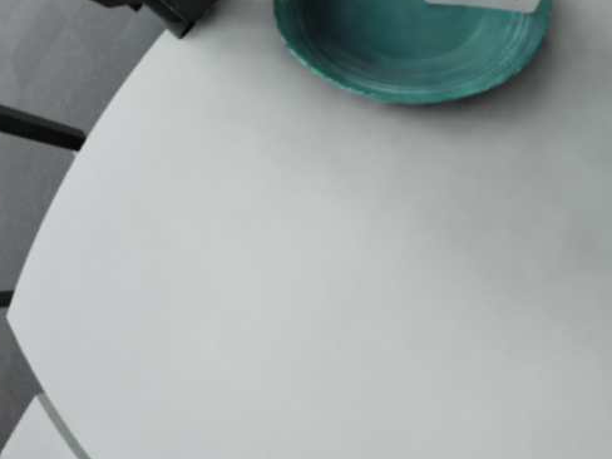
[INFO] the spot at pixel (213, 300) distance to camera: 24 centimetres
[INFO] dist the spot at pixel (70, 93) to the spot at pixel (460, 114): 179 centimetres
[INFO] the spot at pixel (70, 93) depth estimate: 137 centimetres
[INFO] farther from lens, the spot at pixel (215, 149) or the spot at pixel (105, 44): the spot at pixel (105, 44)
[INFO] sensor-to-spot at pixel (174, 454) distance: 25 centimetres
